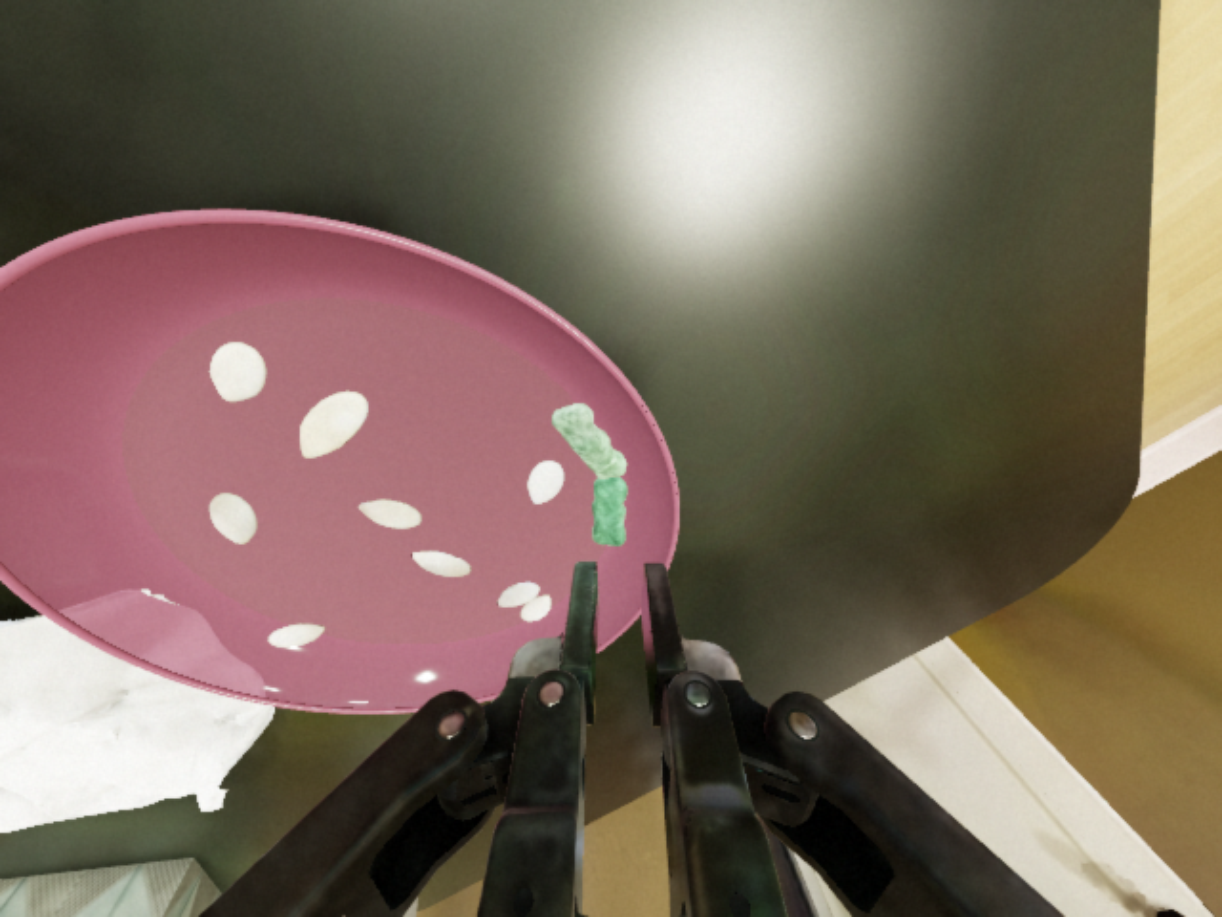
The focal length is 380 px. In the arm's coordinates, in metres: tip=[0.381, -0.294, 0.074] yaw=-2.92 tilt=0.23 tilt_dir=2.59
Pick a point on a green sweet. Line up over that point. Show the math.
Green sweet: pixel (611, 503)
Going straight down, the gripper lands at: (608, 534)
Gap right in the picture: about 0.001 m
Gap up in the picture: about 0.014 m
Picture right, in the arm's axes = (cos(yaw), sin(yaw)) = (cos(-2.92), sin(-2.92)) = (-0.976, -0.220)
Picture up, in the arm's axes = (-sin(yaw), cos(yaw)) = (0.220, -0.976)
Move = gap right * picture right + gap up * picture up = 0.001 * (-0.976, -0.220) + 0.014 * (0.220, -0.976) = (0.002, -0.014) m
Goal = tip + move = (0.381, -0.294) + (0.002, -0.014) = (0.383, -0.308) m
Length of the move = sqrt(0.002^2 + (-0.014)^2) = 0.014 m
Lined up already (within 0.02 m)? 0.014 < 0.02, so yes
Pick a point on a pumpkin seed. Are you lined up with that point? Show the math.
Pumpkin seed: pixel (235, 512)
Going straight down, the gripper lands at: (608, 534)
Gap right in the picture: about -0.114 m
Gap up in the picture: about 0.022 m
Picture right, in the arm's axes = (cos(yaw), sin(yaw)) = (cos(-2.92), sin(-2.92)) = (-0.976, -0.220)
Picture up, in the arm's axes = (-sin(yaw), cos(yaw)) = (0.220, -0.976)
Move = gap right * picture right + gap up * picture up = -0.114 * (-0.976, -0.220) + 0.022 * (0.220, -0.976) = (0.116, 0.004) m
Goal = tip + move = (0.381, -0.294) + (0.116, 0.004) = (0.497, -0.290) m
Length of the move = sqrt(0.116^2 + 0.004^2) = 0.116 m
Lined up (within 0.02 m)? 0.116 >= 0.02, so no
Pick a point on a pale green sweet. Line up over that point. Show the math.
Pale green sweet: pixel (594, 440)
Going straight down, the gripper lands at: (608, 534)
Gap right in the picture: about -0.004 m
Gap up in the picture: about 0.041 m
Picture right, in the arm's axes = (cos(yaw), sin(yaw)) = (cos(-2.92), sin(-2.92)) = (-0.976, -0.220)
Picture up, in the arm's axes = (-sin(yaw), cos(yaw)) = (0.220, -0.976)
Move = gap right * picture right + gap up * picture up = -0.004 * (-0.976, -0.220) + 0.041 * (0.220, -0.976) = (0.013, -0.039) m
Goal = tip + move = (0.381, -0.294) + (0.013, -0.039) = (0.394, -0.333) m
Length of the move = sqrt(0.013^2 + (-0.039)^2) = 0.041 m
Lined up already (within 0.02 m)? 0.041 >= 0.02, so no
